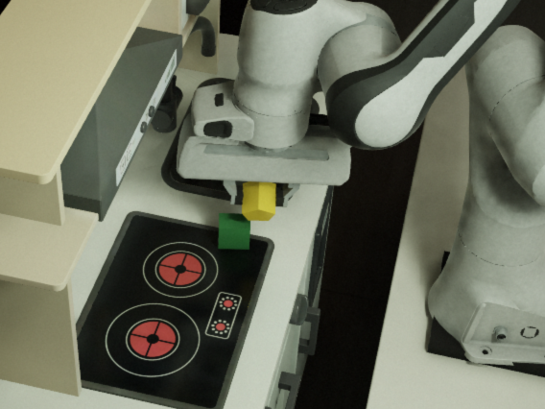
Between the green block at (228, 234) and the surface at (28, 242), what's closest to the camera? the surface at (28, 242)
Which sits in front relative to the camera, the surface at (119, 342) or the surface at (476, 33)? the surface at (476, 33)
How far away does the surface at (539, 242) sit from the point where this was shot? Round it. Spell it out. four feet
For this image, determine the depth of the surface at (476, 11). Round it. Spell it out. four feet
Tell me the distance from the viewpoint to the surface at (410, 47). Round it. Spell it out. four feet
